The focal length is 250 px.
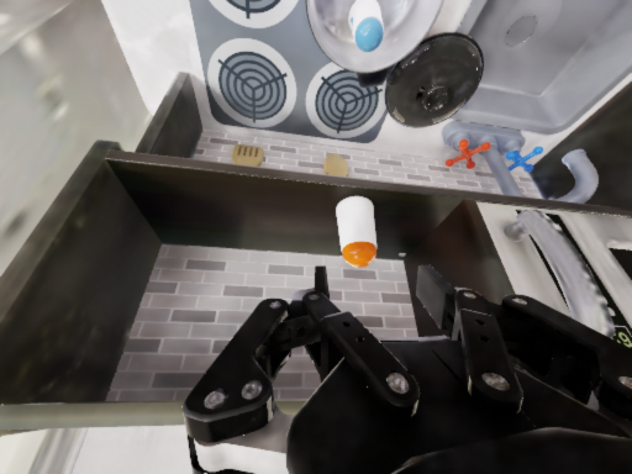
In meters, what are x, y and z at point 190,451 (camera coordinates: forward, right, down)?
(0.068, -0.034, 0.058)

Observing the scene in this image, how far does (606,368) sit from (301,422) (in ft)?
0.293

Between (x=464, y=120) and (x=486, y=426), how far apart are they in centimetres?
43.8

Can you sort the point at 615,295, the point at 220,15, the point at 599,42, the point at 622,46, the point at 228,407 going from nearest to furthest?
the point at 228,407
the point at 615,295
the point at 220,15
the point at 622,46
the point at 599,42

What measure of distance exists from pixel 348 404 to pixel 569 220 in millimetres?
295

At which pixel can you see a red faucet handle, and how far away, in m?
(465, 153), 0.371 m

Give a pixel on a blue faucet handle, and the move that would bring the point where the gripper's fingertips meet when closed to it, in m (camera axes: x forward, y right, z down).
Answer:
[527, 167], offset (0.224, 0.291, -0.134)

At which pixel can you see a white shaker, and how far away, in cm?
[354,210], 21.4 cm

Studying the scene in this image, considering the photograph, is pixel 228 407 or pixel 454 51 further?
pixel 454 51

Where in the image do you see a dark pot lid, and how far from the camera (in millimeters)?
(443,82), 321 millimeters

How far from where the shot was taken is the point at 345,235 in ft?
0.686

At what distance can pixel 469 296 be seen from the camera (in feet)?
0.383

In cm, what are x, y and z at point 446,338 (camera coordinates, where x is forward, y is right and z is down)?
(9.3, 4.7, 3.7)

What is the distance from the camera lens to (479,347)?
0.257ft

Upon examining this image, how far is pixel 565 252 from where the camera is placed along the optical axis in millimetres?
173

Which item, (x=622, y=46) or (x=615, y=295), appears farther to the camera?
(x=622, y=46)

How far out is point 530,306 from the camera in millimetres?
106

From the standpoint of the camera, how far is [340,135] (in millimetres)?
411

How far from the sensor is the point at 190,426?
6.4cm

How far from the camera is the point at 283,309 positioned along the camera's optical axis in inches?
4.28

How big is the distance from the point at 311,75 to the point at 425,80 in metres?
0.145
